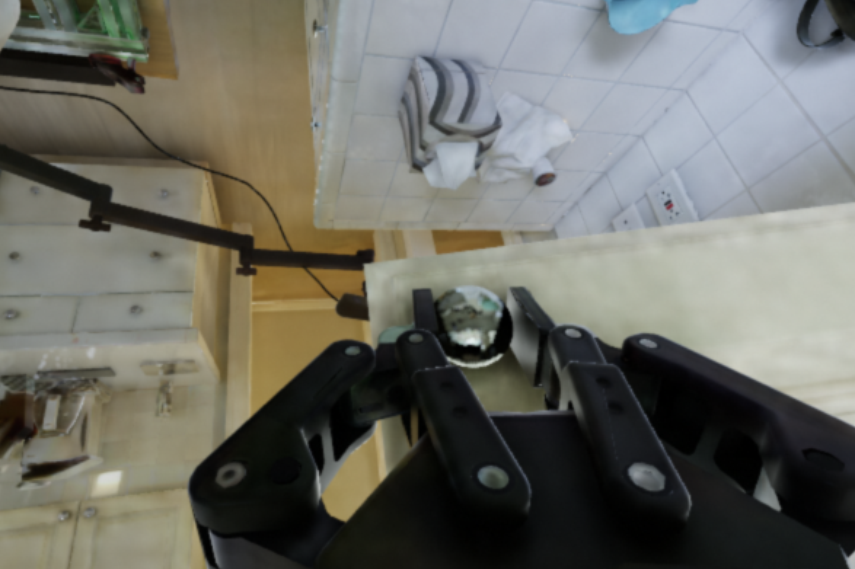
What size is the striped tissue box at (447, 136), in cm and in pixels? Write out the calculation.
True size ≈ 19.8 cm
Endpoints: (443, 187), (455, 59)
Size in the image = sqrt((455 - 443)^2 + (187 - 59)^2) = 129 px
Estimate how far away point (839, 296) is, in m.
0.18
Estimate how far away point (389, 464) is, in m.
0.16
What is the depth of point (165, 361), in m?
1.72
